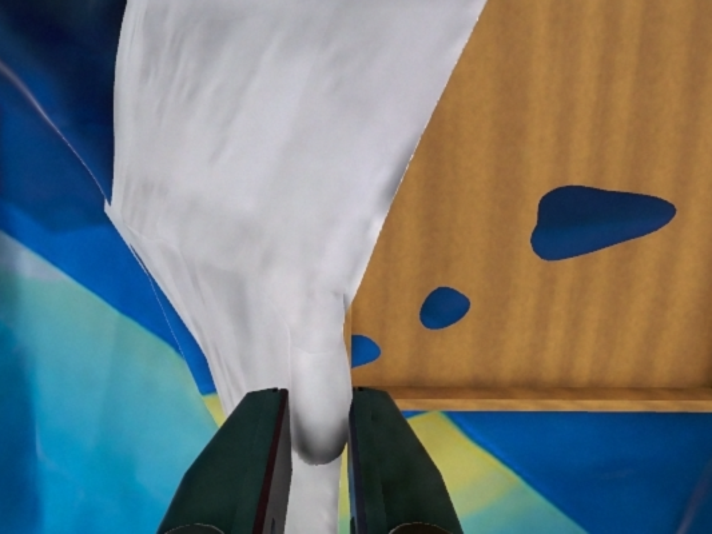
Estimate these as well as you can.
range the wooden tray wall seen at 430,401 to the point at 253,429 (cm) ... 24.8
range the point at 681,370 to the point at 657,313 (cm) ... 4.7
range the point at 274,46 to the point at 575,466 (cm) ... 33.9
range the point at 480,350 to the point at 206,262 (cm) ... 22.9
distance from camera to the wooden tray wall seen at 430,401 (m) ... 0.310
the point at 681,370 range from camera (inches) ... 13.1
